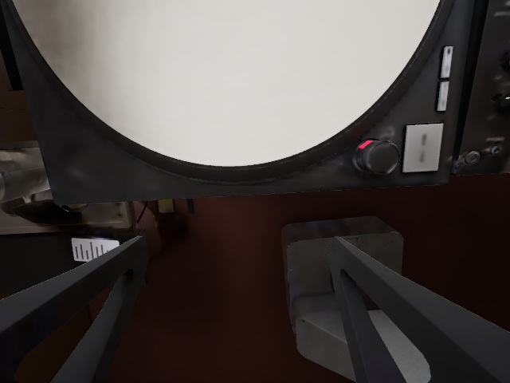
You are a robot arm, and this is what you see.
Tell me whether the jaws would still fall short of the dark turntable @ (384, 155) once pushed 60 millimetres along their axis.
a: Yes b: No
a: Yes
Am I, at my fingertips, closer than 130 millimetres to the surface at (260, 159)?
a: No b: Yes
b: Yes
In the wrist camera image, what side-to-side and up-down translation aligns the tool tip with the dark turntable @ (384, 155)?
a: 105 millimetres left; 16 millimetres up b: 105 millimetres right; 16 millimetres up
b: 105 millimetres right; 16 millimetres up
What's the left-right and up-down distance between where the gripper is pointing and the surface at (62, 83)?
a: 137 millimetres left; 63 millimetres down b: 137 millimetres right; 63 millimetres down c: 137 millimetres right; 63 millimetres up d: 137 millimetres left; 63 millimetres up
d: 137 millimetres left; 63 millimetres up
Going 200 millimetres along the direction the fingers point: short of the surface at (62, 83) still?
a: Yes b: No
b: No
